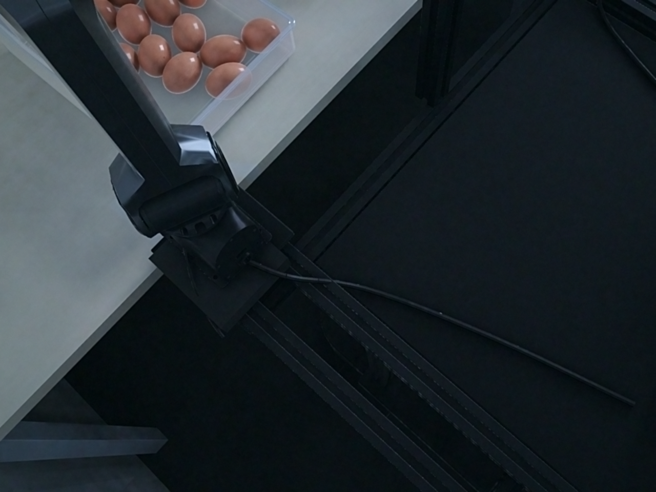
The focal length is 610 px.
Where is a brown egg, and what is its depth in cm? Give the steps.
Position in the image: (217, 45)
Edges: (199, 56), (245, 45)
Size in the image = sqrt((245 - 199)^2 + (56 - 45)^2) = 47 px
Real size: about 5.8 cm
Distance = focal length * real size / size in the image = 610 * 5.8 / 47 = 75.3 cm
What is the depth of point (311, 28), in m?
0.804
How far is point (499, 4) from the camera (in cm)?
166.3
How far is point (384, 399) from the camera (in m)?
1.139
